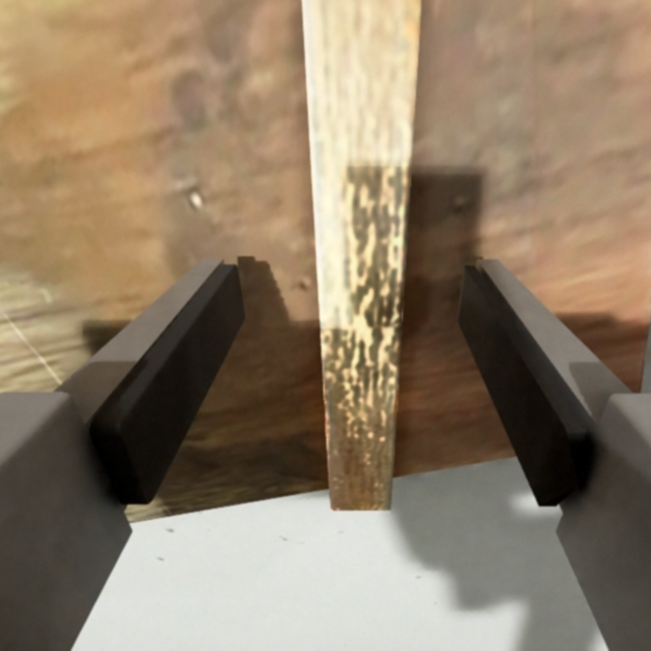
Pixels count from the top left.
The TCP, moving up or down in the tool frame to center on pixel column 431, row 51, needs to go 1.6 in up.
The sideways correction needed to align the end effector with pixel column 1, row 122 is 2.8 in left.
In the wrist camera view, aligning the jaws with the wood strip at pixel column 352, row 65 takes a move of 0.0 in right and 1.5 in up.
